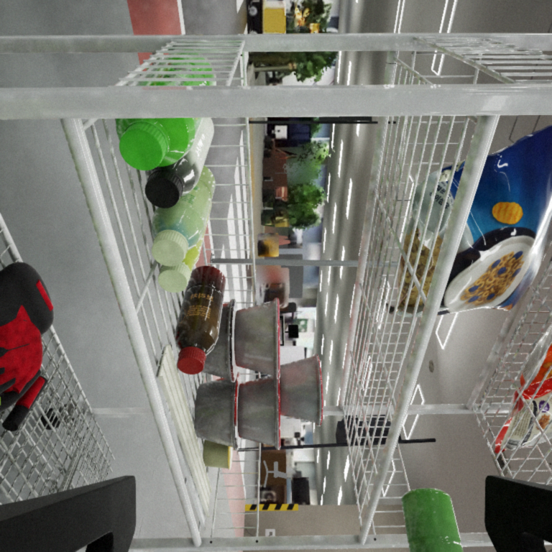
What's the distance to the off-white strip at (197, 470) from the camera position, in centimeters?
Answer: 60.8 cm
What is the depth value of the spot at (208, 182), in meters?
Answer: 0.477 m
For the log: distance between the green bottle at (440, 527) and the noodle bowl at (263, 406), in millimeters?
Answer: 273 mm
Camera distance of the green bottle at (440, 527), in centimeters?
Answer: 45.2 cm
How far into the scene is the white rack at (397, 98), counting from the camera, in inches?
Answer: 9.8 in
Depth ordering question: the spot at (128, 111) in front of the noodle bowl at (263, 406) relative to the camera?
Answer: yes
